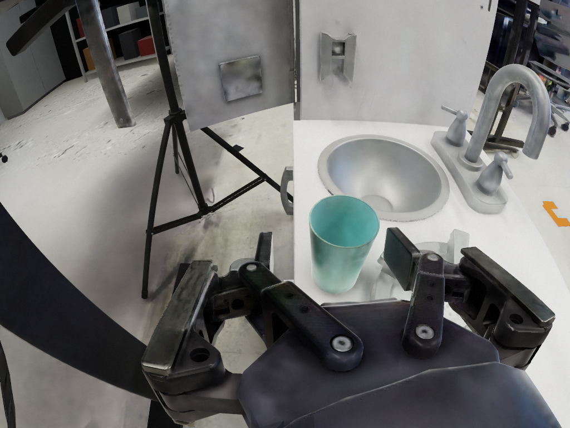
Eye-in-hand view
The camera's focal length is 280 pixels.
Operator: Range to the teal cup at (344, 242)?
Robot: Roughly 22.8 centimeters
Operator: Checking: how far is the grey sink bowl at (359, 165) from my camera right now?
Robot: Roughly 38.9 centimeters
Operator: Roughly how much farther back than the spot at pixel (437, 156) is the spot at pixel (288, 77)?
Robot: Roughly 24.5 centimeters
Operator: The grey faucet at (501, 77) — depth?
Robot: Roughly 21.3 centimeters
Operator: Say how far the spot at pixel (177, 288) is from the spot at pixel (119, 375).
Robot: Roughly 32.0 centimeters
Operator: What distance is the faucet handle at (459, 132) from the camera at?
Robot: Roughly 32.4 centimeters
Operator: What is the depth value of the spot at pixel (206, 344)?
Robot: Roughly 7.5 centimeters
